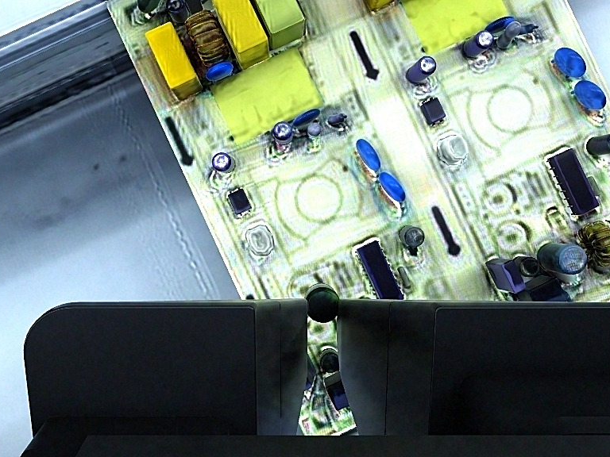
> Find the depth of the short dark capacitor at pixel (321, 300). Tell me briefly.
Approximately 144 millimetres.
> Which one is farther, camera-wise: the point at (175, 51) or the point at (21, 161)? Tell me briefly.
I think the point at (21, 161).
> camera distance: the point at (381, 71) less than the point at (41, 275)? Write 1 for yes and 0 for no.
1
> At what distance from the camera does the point at (171, 439) appear? Tell me briefly.
51 millimetres or so.
